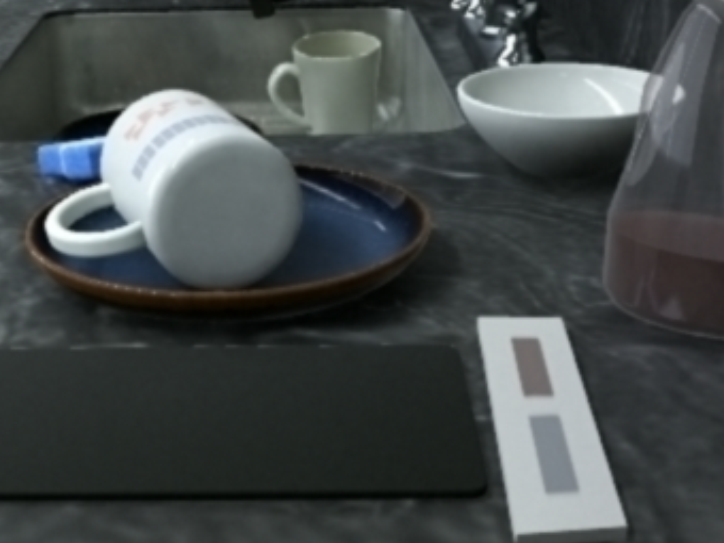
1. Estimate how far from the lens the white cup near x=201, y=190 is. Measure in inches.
26.0 in
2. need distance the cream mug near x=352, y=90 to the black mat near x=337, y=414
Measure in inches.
33.7 in
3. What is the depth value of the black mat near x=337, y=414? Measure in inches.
22.4 in
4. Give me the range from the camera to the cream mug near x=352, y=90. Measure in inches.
54.7 in
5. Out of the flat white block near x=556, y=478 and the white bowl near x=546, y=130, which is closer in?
the flat white block
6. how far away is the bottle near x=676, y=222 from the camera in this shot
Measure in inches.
25.3 in
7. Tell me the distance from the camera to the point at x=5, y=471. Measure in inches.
20.5 in
